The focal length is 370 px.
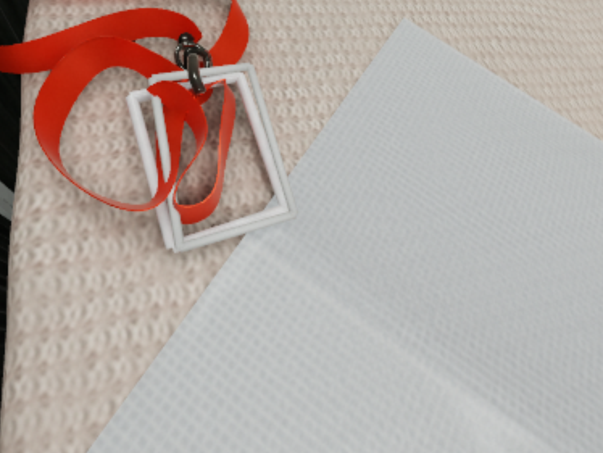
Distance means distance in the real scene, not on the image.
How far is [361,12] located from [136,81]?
5.84 inches

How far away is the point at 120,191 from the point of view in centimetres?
15.2

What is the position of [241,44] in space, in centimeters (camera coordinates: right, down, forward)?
(-3.3, -9.6, 18.2)

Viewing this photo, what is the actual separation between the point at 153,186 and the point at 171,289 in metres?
0.041

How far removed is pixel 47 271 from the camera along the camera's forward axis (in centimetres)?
13.7

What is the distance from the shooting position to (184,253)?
151 mm

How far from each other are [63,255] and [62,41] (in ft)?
0.326

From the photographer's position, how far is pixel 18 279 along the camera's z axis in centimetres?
13.4

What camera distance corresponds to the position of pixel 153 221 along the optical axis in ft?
0.498

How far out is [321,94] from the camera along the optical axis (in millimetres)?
196

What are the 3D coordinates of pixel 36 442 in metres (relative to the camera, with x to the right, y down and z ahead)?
(-0.084, 0.066, 0.122)

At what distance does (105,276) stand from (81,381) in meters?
0.035

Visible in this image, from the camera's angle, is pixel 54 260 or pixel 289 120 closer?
pixel 54 260

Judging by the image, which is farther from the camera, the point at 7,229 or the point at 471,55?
the point at 7,229

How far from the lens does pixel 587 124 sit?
243mm

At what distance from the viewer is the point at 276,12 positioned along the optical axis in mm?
208

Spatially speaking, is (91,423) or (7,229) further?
(7,229)

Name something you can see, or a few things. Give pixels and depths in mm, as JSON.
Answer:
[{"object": "orange lanyard", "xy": [60, 54], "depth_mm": 157}]
